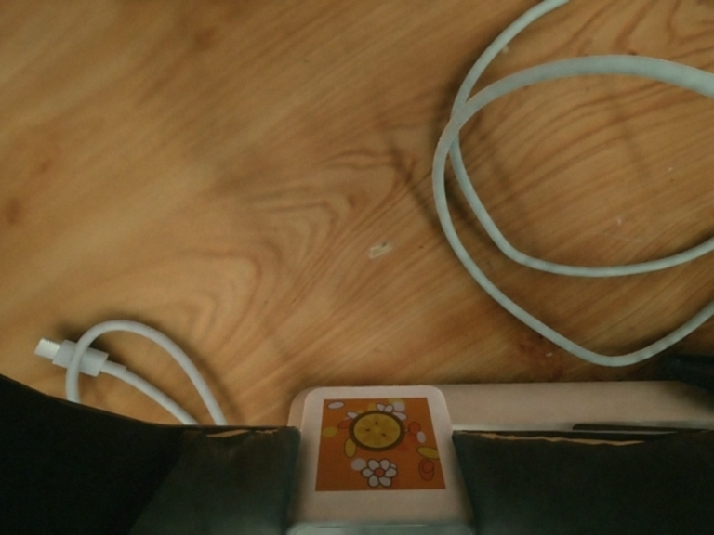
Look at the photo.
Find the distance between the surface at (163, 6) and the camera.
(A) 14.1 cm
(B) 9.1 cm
(A) 14.1 cm

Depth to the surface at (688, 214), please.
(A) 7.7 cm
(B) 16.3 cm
(B) 16.3 cm

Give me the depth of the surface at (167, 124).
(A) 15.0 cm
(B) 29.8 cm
(A) 15.0 cm

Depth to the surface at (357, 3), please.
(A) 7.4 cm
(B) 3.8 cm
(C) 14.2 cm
(C) 14.2 cm

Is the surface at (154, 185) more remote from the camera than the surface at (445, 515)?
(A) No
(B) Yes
(B) Yes

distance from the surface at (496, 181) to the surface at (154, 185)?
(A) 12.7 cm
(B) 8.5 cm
(A) 12.7 cm

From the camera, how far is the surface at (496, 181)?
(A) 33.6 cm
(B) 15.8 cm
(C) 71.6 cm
(B) 15.8 cm

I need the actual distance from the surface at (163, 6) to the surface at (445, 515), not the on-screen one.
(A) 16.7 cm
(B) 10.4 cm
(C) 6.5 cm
(A) 16.7 cm

